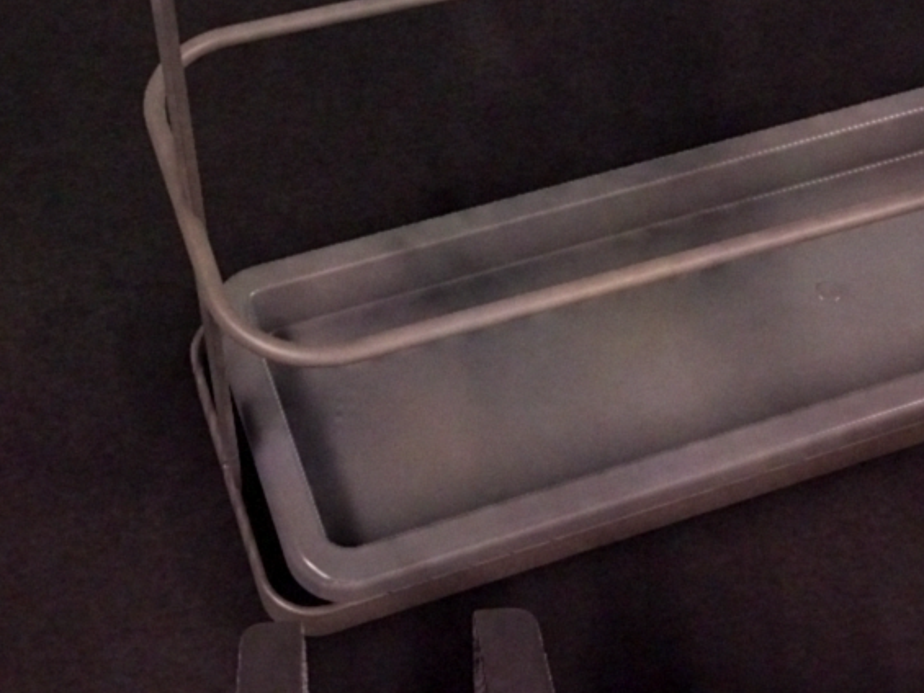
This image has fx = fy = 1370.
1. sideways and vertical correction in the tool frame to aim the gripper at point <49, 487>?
left 5.7 cm, then down 1.5 cm
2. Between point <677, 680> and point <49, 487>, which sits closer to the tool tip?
point <677, 680>
